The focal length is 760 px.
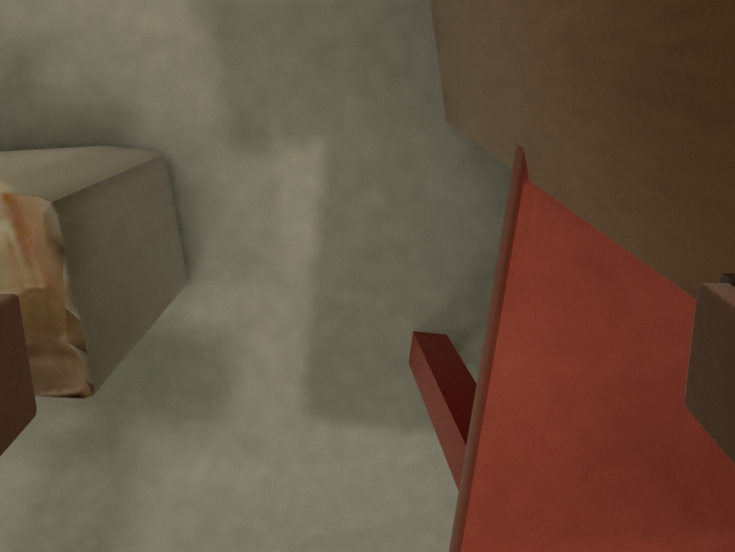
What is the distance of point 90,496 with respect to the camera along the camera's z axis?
0.947 meters

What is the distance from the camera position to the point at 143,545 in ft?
3.170

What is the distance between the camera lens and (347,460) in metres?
0.935

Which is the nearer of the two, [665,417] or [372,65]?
[665,417]

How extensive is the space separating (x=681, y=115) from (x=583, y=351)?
26.1 cm

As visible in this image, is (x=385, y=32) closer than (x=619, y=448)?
No

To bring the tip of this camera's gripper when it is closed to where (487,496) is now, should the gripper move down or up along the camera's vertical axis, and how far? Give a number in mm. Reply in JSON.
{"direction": "down", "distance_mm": 126}

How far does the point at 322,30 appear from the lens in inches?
31.47

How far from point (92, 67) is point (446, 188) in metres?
0.400

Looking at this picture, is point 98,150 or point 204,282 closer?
point 98,150

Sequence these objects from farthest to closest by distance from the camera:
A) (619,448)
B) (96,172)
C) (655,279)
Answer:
(96,172) → (619,448) → (655,279)

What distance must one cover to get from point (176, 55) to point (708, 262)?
2.346ft

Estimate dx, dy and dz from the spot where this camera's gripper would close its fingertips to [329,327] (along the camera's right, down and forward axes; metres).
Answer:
(-0.044, 0.052, 0.803)

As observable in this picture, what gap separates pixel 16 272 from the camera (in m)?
0.530

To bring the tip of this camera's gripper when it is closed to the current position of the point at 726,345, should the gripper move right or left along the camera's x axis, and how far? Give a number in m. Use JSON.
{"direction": "right", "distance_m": 0.037}

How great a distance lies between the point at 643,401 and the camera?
44.7 cm

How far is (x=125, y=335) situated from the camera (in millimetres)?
643

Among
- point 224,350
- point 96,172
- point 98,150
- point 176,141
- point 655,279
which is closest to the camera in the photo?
point 655,279

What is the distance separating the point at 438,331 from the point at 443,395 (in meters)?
0.205

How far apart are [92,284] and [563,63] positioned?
412 mm

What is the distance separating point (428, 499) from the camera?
95.1 cm

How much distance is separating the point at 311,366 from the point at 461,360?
0.639ft

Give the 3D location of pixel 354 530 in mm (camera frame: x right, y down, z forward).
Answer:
(-17, 321, 962)

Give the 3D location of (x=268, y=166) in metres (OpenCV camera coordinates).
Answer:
(-0.109, -0.120, 0.837)

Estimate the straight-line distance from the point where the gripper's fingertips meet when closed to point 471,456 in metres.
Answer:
0.397

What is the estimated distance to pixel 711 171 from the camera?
0.600 ft

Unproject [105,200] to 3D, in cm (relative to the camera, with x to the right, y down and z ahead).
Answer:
(-21.6, -6.2, 62.7)
